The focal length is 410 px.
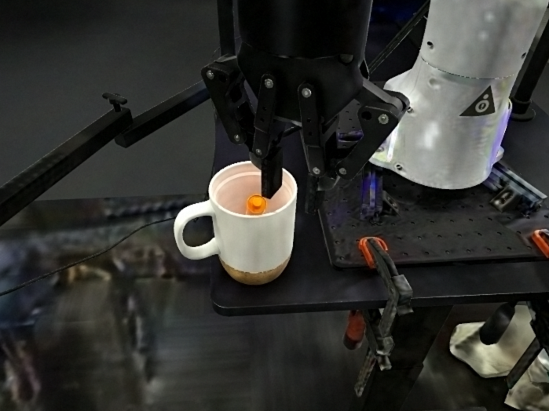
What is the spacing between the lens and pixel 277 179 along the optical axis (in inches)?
12.92

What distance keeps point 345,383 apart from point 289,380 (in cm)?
15.4

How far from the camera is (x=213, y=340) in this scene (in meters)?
1.230

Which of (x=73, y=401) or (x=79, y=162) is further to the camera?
(x=73, y=401)

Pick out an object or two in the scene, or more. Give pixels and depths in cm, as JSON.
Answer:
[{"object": "white mug", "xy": [265, 251], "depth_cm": 42.0}]

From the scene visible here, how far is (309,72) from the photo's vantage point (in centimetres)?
24.5

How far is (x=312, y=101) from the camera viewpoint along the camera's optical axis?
24.8 centimetres

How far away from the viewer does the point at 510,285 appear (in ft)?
1.553

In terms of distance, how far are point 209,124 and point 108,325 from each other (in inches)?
45.98

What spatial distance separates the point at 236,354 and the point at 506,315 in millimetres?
797

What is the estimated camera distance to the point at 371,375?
2.459 ft

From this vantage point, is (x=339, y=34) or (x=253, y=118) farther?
(x=253, y=118)

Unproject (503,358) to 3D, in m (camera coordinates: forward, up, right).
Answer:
(1.175, -0.432, 0.649)

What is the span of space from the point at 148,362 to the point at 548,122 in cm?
112.2

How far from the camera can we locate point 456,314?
1310mm

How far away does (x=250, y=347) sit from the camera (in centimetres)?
121.5

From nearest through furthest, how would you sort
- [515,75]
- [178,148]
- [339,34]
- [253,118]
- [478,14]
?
[339,34]
[253,118]
[478,14]
[515,75]
[178,148]

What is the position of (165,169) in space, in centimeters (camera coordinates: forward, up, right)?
(183.3, 15.8, -48.3)
